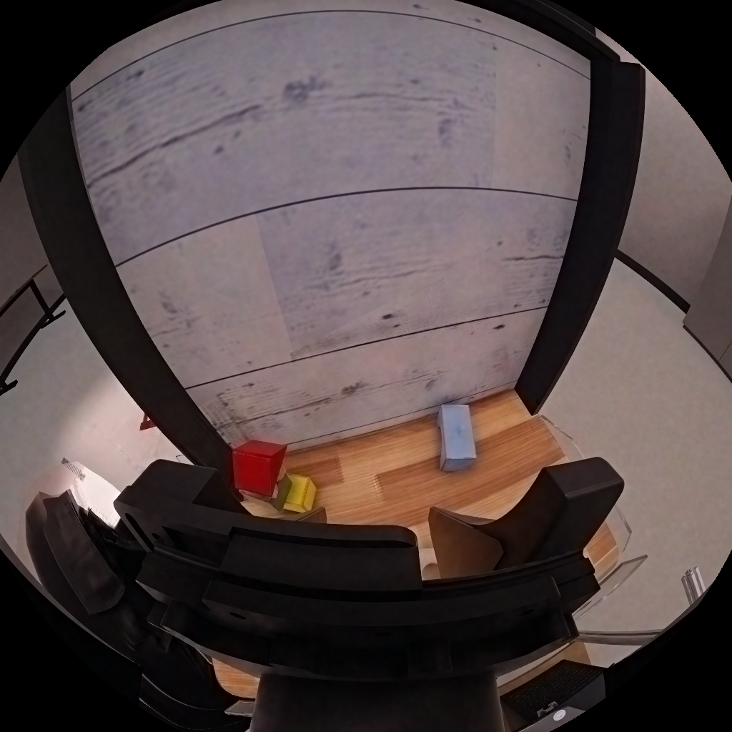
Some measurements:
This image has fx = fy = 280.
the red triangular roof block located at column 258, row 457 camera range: 16 cm
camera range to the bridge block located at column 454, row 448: 24 cm
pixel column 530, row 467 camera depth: 24 cm
